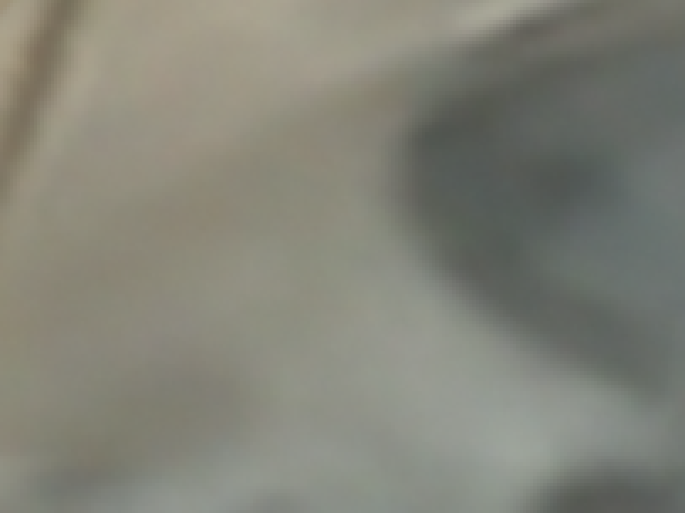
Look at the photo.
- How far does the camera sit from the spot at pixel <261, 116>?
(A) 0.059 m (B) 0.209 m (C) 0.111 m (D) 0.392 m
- B
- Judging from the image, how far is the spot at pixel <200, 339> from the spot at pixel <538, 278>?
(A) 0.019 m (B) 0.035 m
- B
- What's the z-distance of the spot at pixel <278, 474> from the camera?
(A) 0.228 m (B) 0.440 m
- A
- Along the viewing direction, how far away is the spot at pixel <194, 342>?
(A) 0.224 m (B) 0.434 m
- A
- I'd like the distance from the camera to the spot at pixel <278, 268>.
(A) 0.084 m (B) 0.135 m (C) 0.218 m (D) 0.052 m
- C
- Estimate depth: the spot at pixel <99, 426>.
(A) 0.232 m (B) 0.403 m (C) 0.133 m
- A
